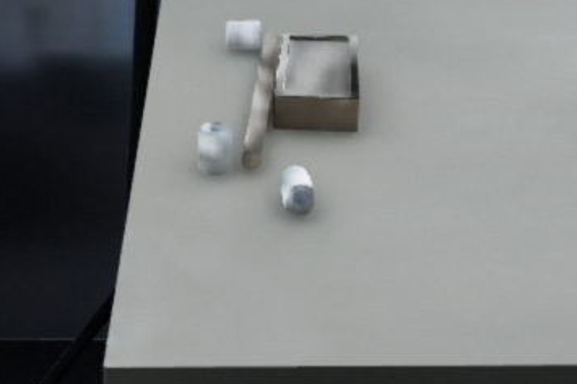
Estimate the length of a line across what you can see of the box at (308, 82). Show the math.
Physical size ~ 4.6 cm
Opposite edges: (274, 82), (358, 82)
Size in pixels = 358 - 274 = 84 px
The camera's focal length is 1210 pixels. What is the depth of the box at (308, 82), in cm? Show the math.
Depth = focal length * physical size / size in pixels = 1210 * 4.6 / 84 = 66.3 cm
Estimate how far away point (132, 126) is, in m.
1.244
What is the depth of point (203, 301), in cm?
48.3
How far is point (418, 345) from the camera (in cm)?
45.6
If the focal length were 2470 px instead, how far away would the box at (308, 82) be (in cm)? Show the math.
Depth = focal length * physical size / size in pixels = 2470 * 4.6 / 84 = 135.3 cm
